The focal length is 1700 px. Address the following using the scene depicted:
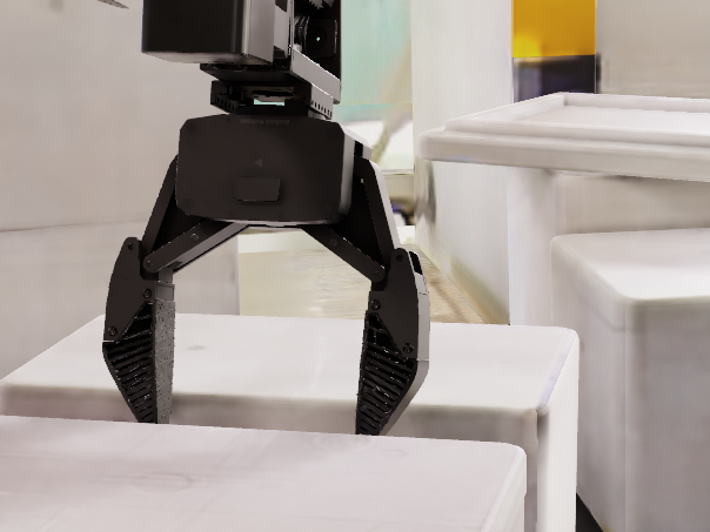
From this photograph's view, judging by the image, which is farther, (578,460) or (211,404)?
(578,460)

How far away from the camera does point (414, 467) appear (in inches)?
28.10

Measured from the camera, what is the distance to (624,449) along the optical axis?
1097 millimetres

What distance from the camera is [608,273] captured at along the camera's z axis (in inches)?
45.08

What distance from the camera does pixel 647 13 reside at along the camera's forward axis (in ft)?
5.622

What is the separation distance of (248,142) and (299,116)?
0.086ft

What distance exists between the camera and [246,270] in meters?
2.025

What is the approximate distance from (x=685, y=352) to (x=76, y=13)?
0.510 m

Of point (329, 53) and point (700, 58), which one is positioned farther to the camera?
point (700, 58)

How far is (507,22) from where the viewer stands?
1.712 metres

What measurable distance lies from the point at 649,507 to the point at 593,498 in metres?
0.082

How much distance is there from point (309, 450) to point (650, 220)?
0.609 metres

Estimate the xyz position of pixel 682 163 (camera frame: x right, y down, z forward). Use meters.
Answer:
(0.239, -0.075, 1.236)

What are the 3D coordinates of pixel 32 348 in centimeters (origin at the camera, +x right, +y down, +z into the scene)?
(-24.7, 6.3, 130.0)

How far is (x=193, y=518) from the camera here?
66.3 centimetres

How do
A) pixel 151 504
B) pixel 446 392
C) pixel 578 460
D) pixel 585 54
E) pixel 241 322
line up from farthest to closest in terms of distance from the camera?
1. pixel 585 54
2. pixel 578 460
3. pixel 241 322
4. pixel 446 392
5. pixel 151 504

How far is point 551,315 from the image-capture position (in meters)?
1.278

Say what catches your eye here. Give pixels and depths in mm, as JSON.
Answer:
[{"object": "loose foam lid", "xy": [641, 129], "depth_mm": 1288}]
